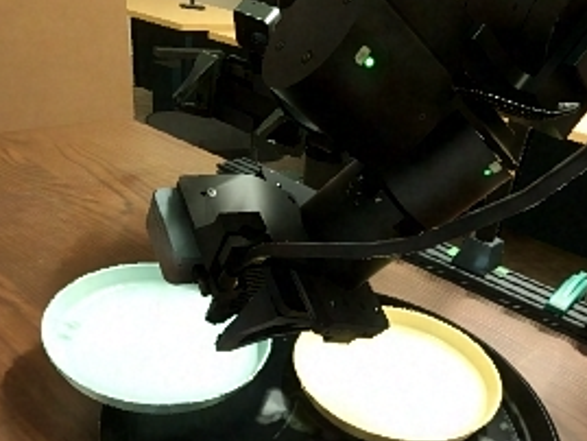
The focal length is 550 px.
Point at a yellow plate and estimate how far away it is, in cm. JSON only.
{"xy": [426, 356], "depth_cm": 53.4}
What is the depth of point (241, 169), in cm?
88.2
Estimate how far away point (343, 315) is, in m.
0.282
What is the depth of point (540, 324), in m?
0.626
